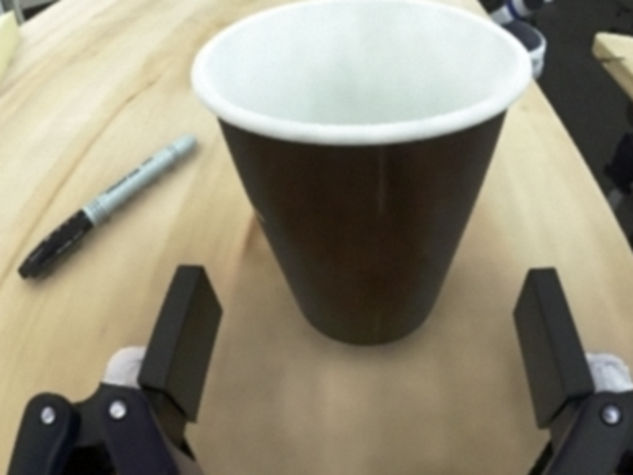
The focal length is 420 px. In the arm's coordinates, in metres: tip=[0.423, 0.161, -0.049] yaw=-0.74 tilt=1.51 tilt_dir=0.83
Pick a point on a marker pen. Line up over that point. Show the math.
Marker pen: pixel (145, 174)
Spot straight below the gripper: (369, 333)
Error right in the image ~ -0.131 m
Error up in the image ~ 0.093 m
Image right, in the arm's axes = (cos(yaw), sin(yaw)) = (cos(-0.74), sin(-0.74)) = (0.738, -0.674)
Image up, in the arm's axes = (-sin(yaw), cos(yaw)) = (0.674, 0.738)
Move = error right * image right + error up * image up = -0.131 * (0.738, -0.674) + 0.093 * (0.674, 0.738) = (-0.034, 0.157) m
New position = tip + move = (0.423, 0.161) + (-0.034, 0.157) = (0.389, 0.318) m
Distance to move = sqrt((-0.034)**2 + 0.157**2) = 0.161 m
Already lined up (within 0.02 m)? 0.161 >= 0.02, so no
